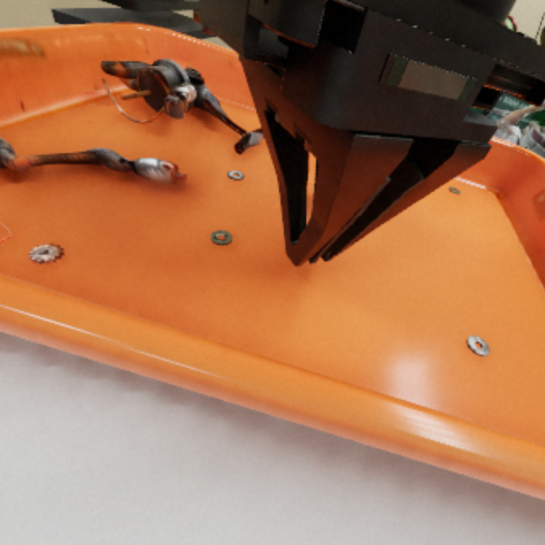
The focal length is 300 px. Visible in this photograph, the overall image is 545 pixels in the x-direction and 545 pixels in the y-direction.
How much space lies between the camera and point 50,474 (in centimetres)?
9.5

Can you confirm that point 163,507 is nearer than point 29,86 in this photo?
Yes

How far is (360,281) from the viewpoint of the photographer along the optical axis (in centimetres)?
15.9

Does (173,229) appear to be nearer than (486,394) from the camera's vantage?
No

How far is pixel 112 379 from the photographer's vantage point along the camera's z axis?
0.114 metres

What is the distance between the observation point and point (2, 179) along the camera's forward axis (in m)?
0.178

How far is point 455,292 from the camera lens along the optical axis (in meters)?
0.163

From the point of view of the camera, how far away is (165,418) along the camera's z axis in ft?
0.350

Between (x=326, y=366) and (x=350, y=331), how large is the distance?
2.3 cm

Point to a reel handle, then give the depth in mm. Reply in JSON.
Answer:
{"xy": [0, 155], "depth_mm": 171}

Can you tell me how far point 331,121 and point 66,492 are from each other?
0.117 m

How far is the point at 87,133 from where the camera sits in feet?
0.741

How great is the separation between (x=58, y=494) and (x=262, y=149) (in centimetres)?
23.5

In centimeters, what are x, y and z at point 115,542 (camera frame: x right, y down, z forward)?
(-3.8, 6.9, 8.5)

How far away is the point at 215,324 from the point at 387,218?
83 mm

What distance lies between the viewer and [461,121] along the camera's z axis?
0.246 ft

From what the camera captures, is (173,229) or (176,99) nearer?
(173,229)

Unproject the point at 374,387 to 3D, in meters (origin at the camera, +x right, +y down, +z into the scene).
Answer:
(0.043, 0.046, 0.117)
